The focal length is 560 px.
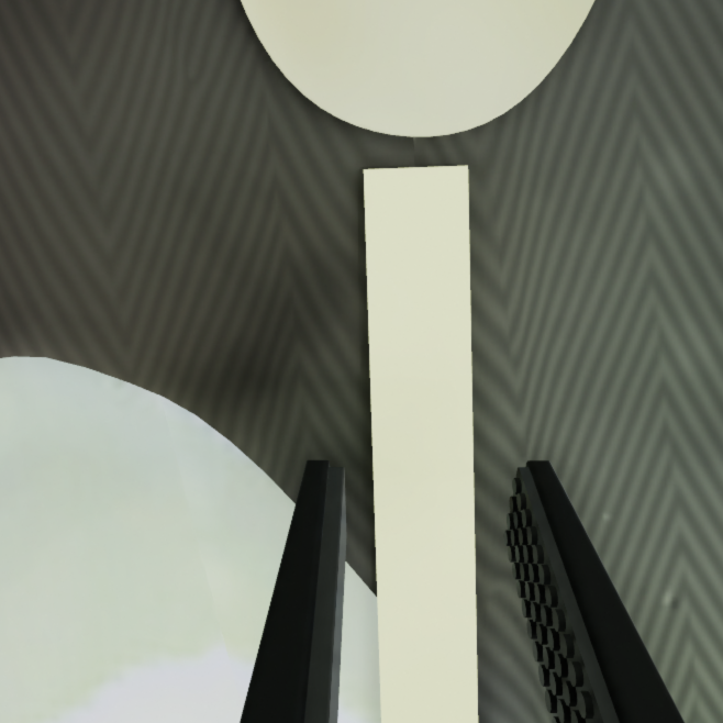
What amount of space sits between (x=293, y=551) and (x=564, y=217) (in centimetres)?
9.8

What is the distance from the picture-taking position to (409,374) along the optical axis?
0.137 metres

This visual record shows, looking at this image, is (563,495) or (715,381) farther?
(715,381)

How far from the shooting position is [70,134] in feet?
0.447

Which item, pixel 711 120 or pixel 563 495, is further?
pixel 711 120

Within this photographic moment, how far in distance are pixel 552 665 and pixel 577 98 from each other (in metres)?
0.120

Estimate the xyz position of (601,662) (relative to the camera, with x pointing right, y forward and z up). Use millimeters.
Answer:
(33, 77, -41)

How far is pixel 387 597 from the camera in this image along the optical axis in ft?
0.472

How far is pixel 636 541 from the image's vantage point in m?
0.143

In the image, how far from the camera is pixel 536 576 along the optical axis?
0.097 meters

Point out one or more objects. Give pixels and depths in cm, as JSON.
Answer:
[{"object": "cream strip", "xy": [411, 407], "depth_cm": 13.8}]

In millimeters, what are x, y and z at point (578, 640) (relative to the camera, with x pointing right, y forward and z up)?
(31, 80, -39)

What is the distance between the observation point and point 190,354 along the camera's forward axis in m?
0.141

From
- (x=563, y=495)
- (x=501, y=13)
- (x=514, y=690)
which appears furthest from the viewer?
(x=514, y=690)

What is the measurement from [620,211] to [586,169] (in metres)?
0.013

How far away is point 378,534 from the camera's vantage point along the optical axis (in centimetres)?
14.2

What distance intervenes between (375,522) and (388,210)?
0.077 meters

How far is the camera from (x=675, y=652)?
145mm
